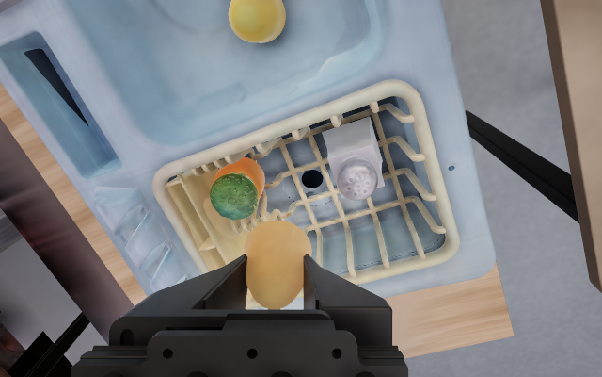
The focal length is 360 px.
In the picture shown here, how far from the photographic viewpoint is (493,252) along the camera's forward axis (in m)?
0.25

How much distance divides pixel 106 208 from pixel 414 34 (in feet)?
0.72

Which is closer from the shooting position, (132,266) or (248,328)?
(248,328)

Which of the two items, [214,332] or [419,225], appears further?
[419,225]

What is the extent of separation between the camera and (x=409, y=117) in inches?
8.31

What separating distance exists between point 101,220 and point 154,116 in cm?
8.8

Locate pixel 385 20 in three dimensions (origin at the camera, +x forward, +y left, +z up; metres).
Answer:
(0.199, -0.047, 0.093)

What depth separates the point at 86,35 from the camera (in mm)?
219

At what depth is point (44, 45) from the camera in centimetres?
25.3

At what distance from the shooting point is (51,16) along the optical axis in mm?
210

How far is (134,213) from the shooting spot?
0.833ft

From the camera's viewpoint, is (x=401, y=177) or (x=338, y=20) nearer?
(x=338, y=20)

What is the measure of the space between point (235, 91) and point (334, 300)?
0.20 metres

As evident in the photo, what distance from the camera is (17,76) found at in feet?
0.76

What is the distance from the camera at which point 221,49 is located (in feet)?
0.86

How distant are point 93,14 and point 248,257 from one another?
0.611ft

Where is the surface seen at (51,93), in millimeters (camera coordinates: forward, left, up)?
(252, 176, 67)
